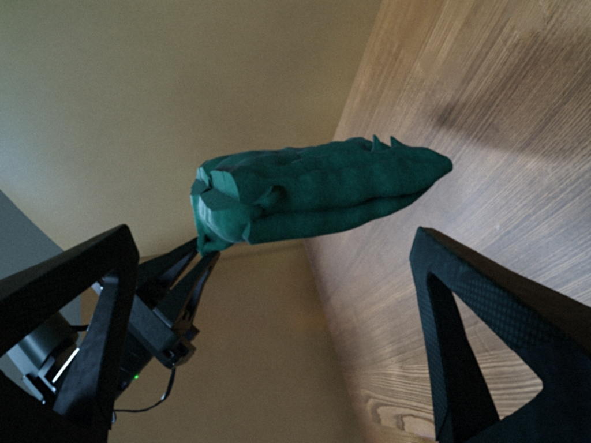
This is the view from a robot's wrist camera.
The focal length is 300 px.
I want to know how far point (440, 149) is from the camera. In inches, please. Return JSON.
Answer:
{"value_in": 13.8}
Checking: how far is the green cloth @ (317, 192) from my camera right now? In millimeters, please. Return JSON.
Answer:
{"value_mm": 187}
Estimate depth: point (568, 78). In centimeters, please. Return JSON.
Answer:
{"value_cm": 16.0}
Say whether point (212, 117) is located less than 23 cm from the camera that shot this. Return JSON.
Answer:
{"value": false}
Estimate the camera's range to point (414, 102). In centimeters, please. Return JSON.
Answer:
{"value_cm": 37.9}
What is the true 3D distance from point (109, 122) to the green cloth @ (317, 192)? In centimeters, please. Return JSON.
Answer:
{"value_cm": 46.2}
